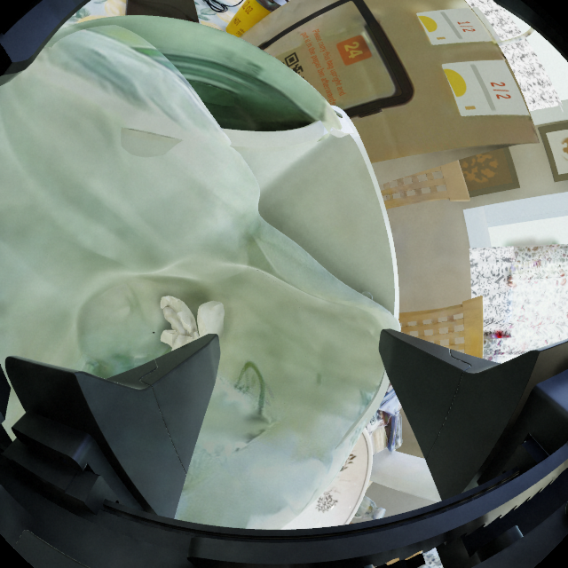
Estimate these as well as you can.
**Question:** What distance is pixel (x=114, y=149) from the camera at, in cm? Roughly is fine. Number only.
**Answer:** 6

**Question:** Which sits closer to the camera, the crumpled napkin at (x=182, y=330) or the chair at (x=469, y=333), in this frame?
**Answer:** crumpled napkin

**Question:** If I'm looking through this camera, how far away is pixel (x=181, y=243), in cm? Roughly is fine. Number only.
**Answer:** 13

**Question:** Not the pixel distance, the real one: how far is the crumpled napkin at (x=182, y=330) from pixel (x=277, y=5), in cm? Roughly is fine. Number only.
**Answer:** 54

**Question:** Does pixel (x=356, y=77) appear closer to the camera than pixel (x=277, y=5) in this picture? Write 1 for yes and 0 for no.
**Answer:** 1

